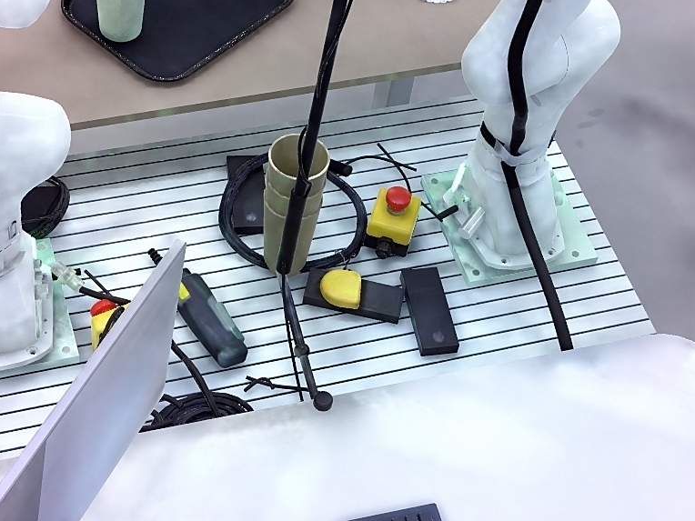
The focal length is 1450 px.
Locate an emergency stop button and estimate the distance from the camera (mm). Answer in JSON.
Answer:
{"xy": [387, 210], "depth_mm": 2290}

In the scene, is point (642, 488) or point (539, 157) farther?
point (539, 157)

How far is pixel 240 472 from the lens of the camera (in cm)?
198.1

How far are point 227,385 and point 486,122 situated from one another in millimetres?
559

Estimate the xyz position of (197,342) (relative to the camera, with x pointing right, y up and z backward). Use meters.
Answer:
(-0.224, -0.122, -2.171)

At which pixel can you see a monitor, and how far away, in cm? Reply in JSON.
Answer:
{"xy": [80, 435], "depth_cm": 161.4}

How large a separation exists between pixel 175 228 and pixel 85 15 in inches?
14.87

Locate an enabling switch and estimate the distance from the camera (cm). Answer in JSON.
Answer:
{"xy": [218, 332], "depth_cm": 213.7}

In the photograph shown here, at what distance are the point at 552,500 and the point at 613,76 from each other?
1.906m

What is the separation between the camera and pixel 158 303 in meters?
1.690

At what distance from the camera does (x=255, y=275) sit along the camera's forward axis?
7.416 ft

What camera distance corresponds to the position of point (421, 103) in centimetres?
253.6

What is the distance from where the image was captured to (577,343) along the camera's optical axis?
7.398 feet

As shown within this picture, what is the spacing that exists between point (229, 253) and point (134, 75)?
1.038 ft

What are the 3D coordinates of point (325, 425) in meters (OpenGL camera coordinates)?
(-0.031, -0.231, -2.041)

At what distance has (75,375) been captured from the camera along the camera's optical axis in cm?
211.0

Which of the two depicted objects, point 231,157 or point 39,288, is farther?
point 231,157

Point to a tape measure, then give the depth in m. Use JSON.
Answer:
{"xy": [339, 284], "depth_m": 2.219}

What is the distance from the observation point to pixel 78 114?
222.0 centimetres

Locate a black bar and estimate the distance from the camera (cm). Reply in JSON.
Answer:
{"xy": [428, 295], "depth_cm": 225.0}

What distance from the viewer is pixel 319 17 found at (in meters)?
2.408

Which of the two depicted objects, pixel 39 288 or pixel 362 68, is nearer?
pixel 39 288
